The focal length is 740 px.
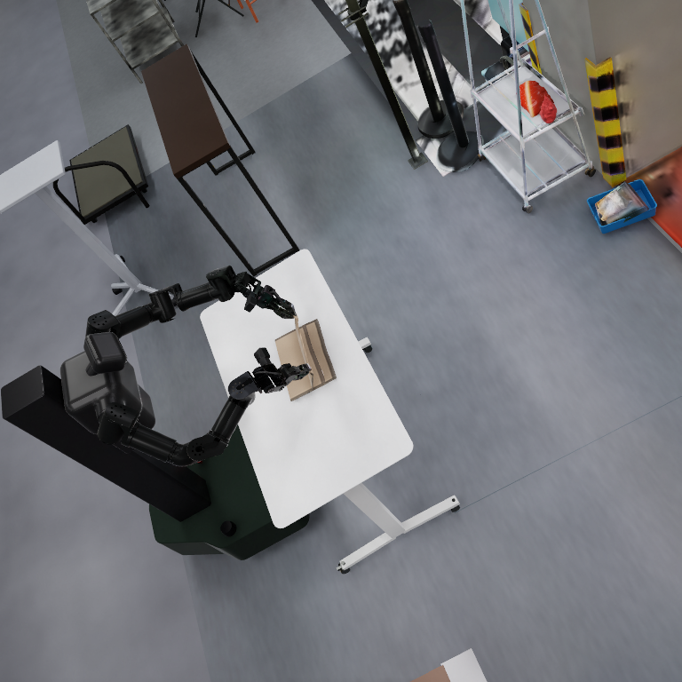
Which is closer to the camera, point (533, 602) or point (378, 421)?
point (378, 421)

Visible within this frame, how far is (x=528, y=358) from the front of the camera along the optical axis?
11.768ft

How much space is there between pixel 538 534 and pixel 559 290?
1247 mm

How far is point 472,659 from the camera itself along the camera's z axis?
116.75 inches

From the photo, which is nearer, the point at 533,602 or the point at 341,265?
the point at 533,602

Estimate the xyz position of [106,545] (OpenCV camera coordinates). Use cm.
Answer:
(-124.5, 108.5, 393.7)

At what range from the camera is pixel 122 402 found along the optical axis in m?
2.616

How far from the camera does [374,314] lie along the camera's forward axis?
13.403 ft

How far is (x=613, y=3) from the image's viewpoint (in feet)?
10.249

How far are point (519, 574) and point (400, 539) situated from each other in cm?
54.8

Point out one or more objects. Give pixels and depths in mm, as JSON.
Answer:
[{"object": "beige towel", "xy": [294, 346], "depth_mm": 3116}, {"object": "rack", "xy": [522, 155], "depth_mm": 3747}, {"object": "clear plastic package", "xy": [628, 193], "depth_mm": 3724}]

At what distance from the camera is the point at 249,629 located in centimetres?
338.8

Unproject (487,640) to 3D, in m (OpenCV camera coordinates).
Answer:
(0.587, 1.204, 2.984)

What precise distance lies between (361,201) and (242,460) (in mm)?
1896

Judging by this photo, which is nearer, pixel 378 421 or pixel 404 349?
pixel 378 421

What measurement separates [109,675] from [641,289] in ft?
10.279

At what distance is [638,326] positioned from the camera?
11.358 ft

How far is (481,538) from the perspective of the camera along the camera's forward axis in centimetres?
321.0
